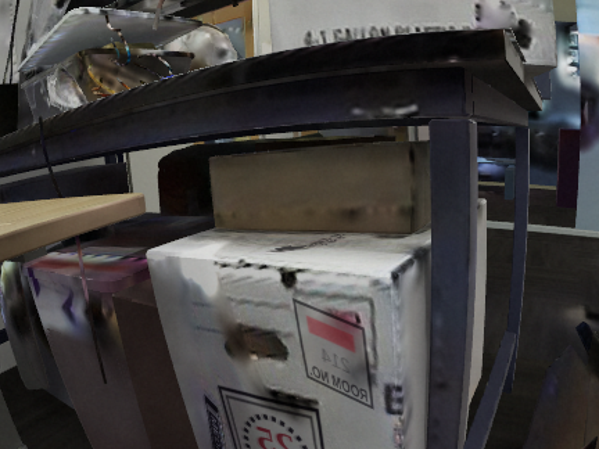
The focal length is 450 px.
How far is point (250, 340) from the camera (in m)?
0.47
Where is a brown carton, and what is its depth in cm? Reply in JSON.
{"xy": [290, 176], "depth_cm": 52.0}
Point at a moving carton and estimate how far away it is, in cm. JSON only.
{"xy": [341, 311], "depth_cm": 39.6}
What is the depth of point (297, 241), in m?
0.49
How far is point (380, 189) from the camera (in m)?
0.47
